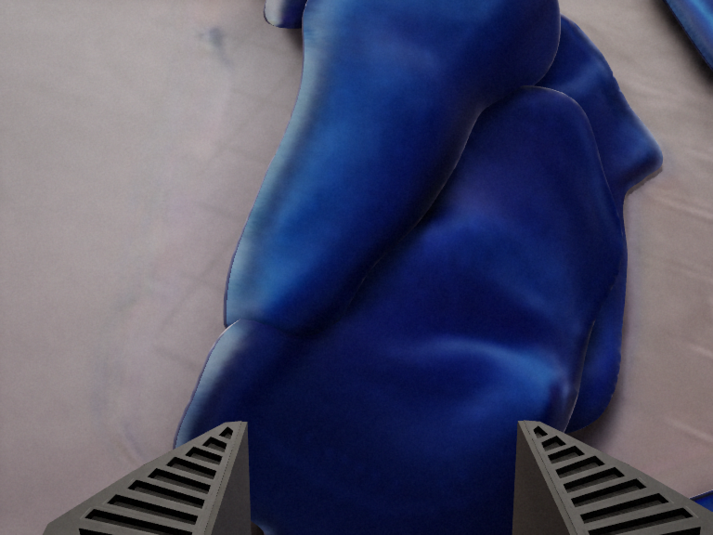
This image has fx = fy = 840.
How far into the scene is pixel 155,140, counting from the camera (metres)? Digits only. 0.406
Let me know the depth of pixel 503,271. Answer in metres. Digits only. 0.303
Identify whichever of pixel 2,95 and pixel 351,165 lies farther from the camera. pixel 2,95
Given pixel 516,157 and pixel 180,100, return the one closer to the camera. pixel 516,157
